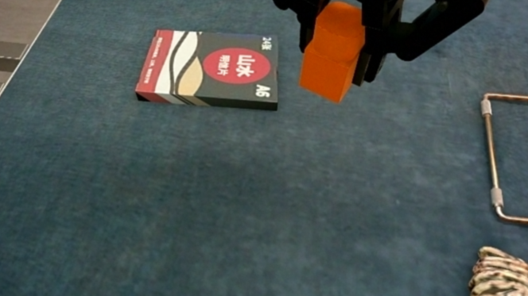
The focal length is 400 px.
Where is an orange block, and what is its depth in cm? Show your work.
Location: (327, 52)
Endpoints: (319, 95), (348, 4)
Size in pixels = sqrt((348 - 319)^2 + (95 - 4)^2) = 96 px
Physical size: about 6.1 cm
Distance from the camera = focal length * physical size / size in pixels = 400 * 6.1 / 96 = 25.4 cm
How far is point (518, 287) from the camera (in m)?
0.295
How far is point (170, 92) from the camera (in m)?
0.430
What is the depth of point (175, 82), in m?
0.437
